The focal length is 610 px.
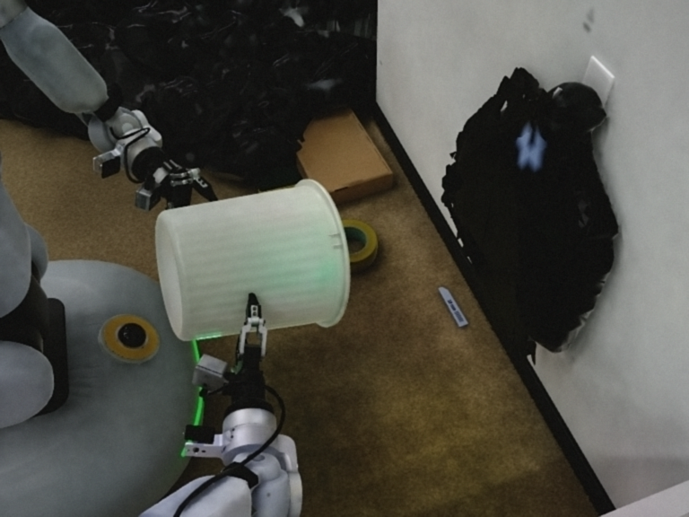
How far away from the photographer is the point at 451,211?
1146 mm

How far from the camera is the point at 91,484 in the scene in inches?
35.25

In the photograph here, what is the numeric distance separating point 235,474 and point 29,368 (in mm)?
281

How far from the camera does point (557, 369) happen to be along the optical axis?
1.054 metres

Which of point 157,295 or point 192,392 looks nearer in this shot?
point 192,392

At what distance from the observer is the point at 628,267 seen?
2.587 ft

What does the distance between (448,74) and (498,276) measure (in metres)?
0.434

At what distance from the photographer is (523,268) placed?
2.799 ft

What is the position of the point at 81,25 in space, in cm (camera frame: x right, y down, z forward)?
(-71.8, -63.4, 165.4)

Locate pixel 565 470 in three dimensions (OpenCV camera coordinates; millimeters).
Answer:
(393, 377, 1078)

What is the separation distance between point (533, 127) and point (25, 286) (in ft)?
2.137

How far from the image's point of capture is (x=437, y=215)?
1403mm

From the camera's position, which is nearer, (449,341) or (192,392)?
(192,392)

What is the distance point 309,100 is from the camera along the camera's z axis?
158.1cm

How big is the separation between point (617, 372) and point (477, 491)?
343 mm

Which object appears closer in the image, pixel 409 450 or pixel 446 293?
pixel 409 450

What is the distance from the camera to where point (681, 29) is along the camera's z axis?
1.985 feet
